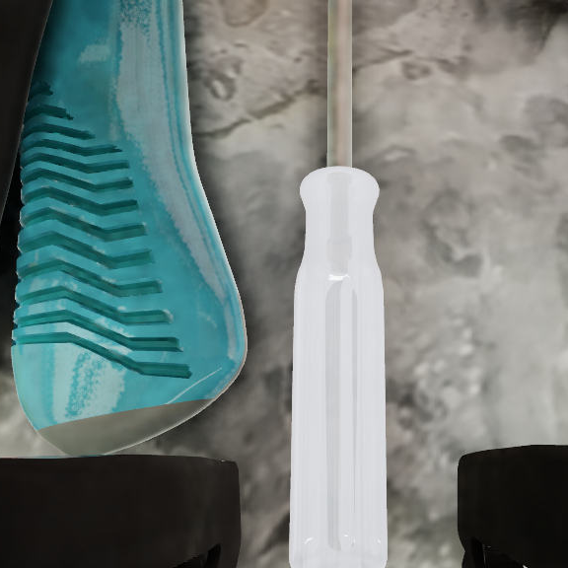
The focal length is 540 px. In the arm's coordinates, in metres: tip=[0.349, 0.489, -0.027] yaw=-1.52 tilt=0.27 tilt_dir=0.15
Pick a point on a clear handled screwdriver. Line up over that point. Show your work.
Clear handled screwdriver: pixel (323, 305)
Where the gripper would land: (337, 497)
Error right in the image ≈ -0.002 m
Error up in the image ≈ 0.030 m
Image right, in the arm's axes = (cos(yaw), sin(yaw)) = (cos(-1.52), sin(-1.52)) = (0.051, -0.999)
Image up, in the arm's axes = (-sin(yaw), cos(yaw)) = (0.999, 0.051)
Move = error right * image right + error up * image up = -0.002 * (0.051, -0.999) + 0.030 * (0.999, 0.051) = (0.030, 0.004) m
Goal = tip + move = (0.349, 0.489) + (0.030, 0.004) = (0.379, 0.493) m
Distance to move = sqrt(0.030^2 + 0.004^2) = 0.030 m
Lined up before moving (within 0.02 m)? 0.030 >= 0.02, so no
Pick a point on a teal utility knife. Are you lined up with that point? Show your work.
Teal utility knife: pixel (109, 186)
Where the gripper would land: (337, 497)
Error right in the image ≈ -0.039 m
Error up in the image ≈ 0.050 m
Image right, in the arm's axes = (cos(yaw), sin(yaw)) = (cos(-1.52), sin(-1.52)) = (0.051, -0.999)
Image up, in the arm's axes = (-sin(yaw), cos(yaw)) = (0.999, 0.051)
Move = error right * image right + error up * image up = -0.039 * (0.051, -0.999) + 0.050 * (0.999, 0.051) = (0.048, 0.042) m
Goal = tip + move = (0.349, 0.489) + (0.048, 0.042) = (0.397, 0.531) m
Distance to move = sqrt(0.048^2 + 0.042^2) = 0.064 m
Lined up (within 0.02 m)? 0.064 >= 0.02, so no
